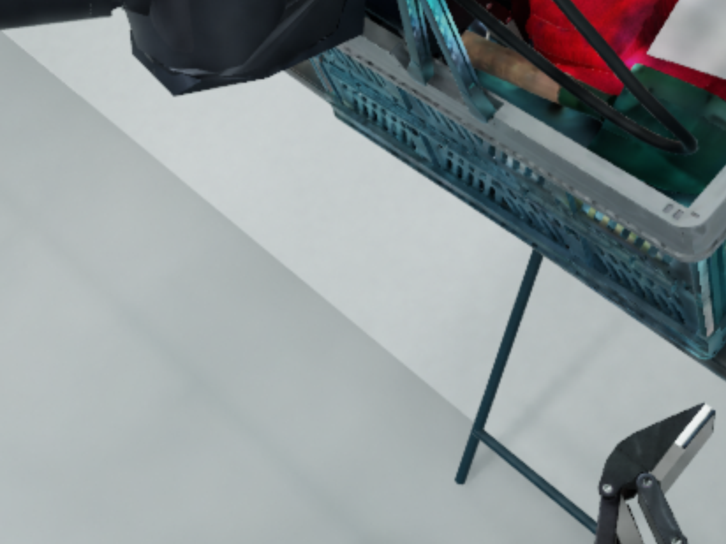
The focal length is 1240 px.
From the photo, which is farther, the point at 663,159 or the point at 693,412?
the point at 663,159

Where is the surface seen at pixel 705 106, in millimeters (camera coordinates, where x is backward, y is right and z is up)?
(-698, 193, 93)

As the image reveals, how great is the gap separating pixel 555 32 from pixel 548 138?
0.637ft

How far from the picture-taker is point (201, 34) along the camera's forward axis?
0.554 meters

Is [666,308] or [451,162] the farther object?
[451,162]

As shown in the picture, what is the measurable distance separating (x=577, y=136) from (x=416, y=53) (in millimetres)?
180

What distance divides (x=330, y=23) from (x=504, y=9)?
0.181m

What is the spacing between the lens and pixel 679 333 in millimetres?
662

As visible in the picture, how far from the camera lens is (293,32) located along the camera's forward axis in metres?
0.576

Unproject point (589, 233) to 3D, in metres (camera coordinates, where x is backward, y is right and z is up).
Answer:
(-0.648, 0.118, 0.020)

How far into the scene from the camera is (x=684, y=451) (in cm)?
49.4

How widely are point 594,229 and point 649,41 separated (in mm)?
158

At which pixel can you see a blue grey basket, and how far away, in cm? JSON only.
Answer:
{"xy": [372, 90], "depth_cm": 73.0}

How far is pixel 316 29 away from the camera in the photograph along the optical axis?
0.585 meters

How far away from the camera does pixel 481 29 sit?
2.648 ft

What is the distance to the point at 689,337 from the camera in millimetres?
658

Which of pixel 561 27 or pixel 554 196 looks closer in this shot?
pixel 554 196

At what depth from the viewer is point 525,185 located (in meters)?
0.669
